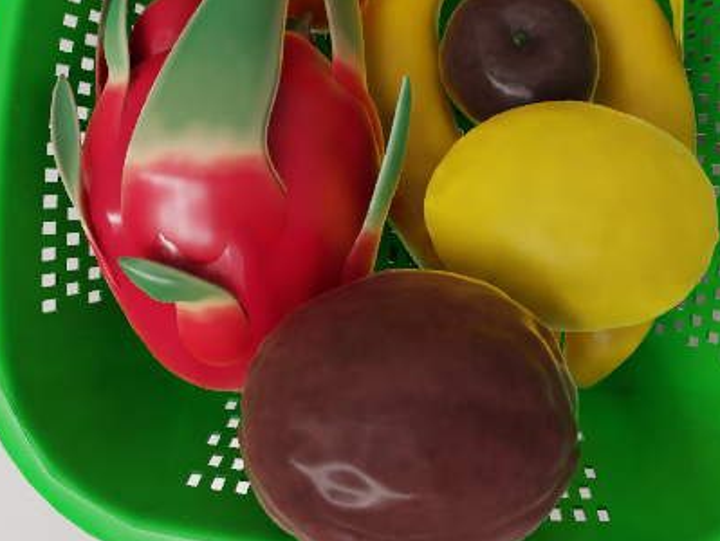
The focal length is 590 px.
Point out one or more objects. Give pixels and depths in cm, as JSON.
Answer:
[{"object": "red fake dragon fruit", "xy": [280, 137], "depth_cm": 13.9}, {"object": "dark reddish-brown fruit", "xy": [390, 383], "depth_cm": 10.8}, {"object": "yellow fake fruit", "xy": [549, 217], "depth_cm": 13.0}]

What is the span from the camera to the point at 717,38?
0.177 metres

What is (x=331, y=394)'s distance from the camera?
11.0 centimetres

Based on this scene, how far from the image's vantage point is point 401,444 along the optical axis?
0.345ft

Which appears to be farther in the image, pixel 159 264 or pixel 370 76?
pixel 370 76

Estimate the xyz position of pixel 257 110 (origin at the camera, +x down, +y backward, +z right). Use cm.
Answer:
(-3.7, -13.3, -2.4)

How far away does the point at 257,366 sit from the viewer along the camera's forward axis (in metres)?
0.127

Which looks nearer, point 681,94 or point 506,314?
point 506,314

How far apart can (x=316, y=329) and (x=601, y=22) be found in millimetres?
143

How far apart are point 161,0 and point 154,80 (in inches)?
1.12

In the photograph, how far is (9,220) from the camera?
14.8 cm

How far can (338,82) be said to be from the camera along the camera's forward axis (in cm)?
15.8

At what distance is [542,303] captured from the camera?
0.468ft

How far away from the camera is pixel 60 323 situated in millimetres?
171

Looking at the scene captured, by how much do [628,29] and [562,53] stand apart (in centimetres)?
3.9

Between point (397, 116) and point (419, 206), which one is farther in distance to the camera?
point (419, 206)

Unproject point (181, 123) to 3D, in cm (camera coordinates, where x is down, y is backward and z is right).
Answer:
(-3.4, -13.0, -4.1)

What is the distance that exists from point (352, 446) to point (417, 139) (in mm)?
110
